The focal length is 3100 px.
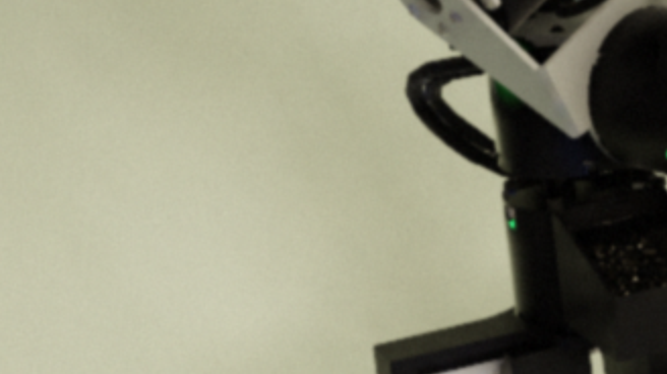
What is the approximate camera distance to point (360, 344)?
51.77 inches

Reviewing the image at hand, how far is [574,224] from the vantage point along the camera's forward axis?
1092mm

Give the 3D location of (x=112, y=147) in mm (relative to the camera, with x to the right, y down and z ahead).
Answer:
(-98, -18, 1378)

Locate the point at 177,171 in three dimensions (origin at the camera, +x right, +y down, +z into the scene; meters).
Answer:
(-0.069, -0.007, 1.368)

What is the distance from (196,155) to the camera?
137.3 centimetres

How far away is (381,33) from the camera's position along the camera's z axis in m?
1.40

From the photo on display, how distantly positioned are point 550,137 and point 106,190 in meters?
0.33

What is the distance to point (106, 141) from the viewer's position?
1379 millimetres

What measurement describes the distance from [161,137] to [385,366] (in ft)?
0.98

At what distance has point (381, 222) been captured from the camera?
4.423ft

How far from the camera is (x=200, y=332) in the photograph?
1.32m

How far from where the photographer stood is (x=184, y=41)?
1.41m

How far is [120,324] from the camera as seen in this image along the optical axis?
1327 millimetres

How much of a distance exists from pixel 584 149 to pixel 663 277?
2.17 inches

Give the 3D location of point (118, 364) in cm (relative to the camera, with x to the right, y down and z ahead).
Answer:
(-9.1, 7.6, 131.6)
